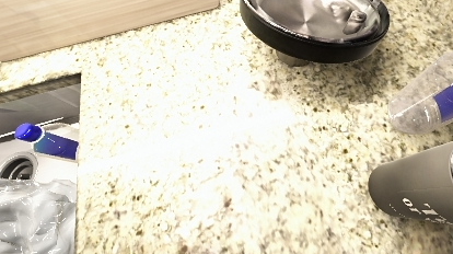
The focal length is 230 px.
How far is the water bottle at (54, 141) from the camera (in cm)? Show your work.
True span ≈ 6.5 cm
Opposite edges: (51, 158), (58, 123)
Span in pixels = sqrt((58 - 51)^2 + (158 - 123)^2) = 36 px
Distance from the camera = focal length * true span / span in pixels = 230 * 6.5 / 36 = 41.5 cm
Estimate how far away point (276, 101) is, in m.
0.386
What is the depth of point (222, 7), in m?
0.475
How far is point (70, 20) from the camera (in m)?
0.426
